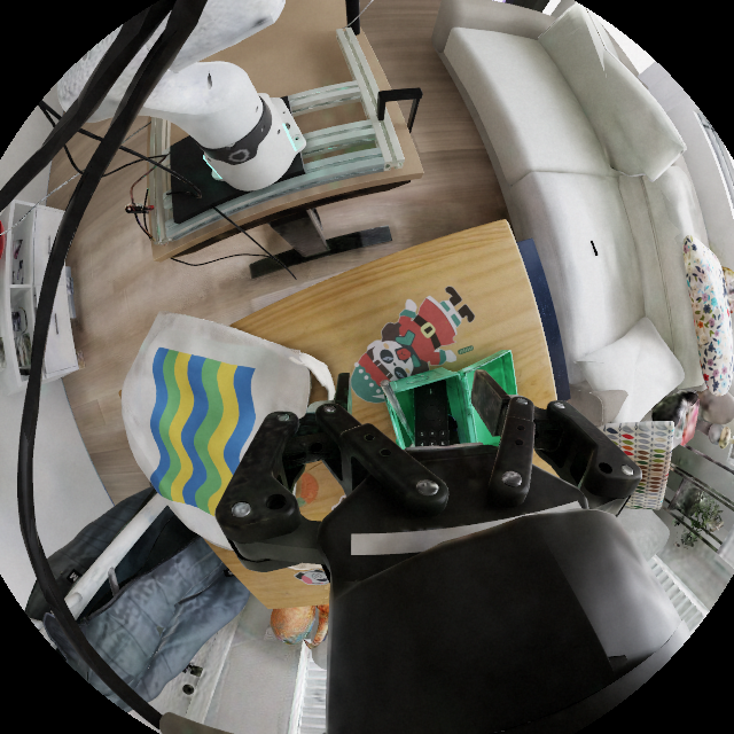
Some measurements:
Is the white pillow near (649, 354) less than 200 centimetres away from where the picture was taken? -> yep
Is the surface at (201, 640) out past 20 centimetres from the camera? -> yep
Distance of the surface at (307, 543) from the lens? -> 6.6 centimetres
